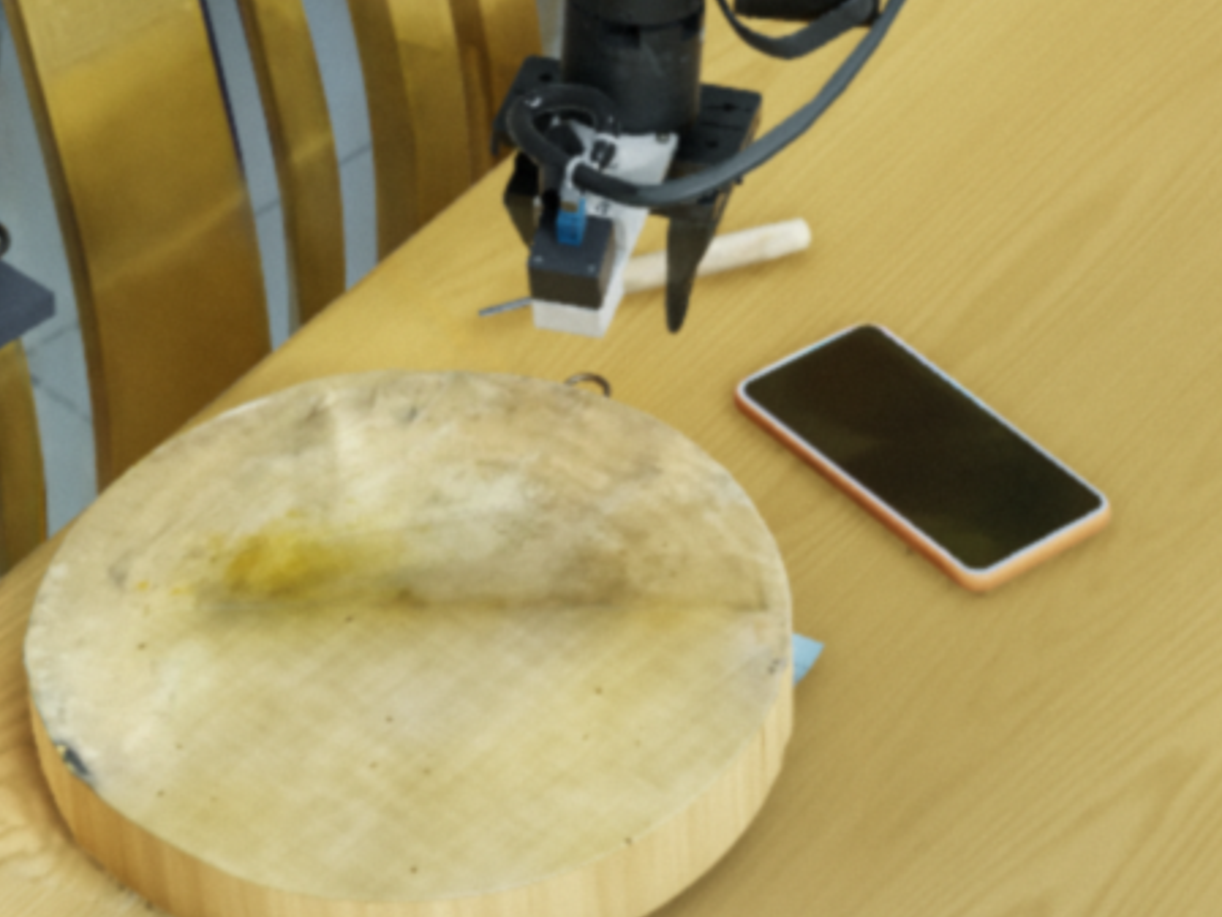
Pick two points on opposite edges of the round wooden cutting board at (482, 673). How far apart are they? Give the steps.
Physical size ~ 30.4 cm
Endpoints: (24, 673), (791, 673)
Apparent size = 791 - 24 = 767 px
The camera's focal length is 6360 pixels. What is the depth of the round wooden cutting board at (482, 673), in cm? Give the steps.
Depth = focal length * physical size / apparent size = 6360 * 30.4 / 767 = 252.1 cm
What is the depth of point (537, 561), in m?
2.559
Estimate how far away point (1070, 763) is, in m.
2.552
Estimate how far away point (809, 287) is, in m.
2.793
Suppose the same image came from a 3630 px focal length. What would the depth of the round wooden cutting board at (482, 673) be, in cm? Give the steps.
Depth = focal length * physical size / apparent size = 3630 * 30.4 / 767 = 143.9 cm
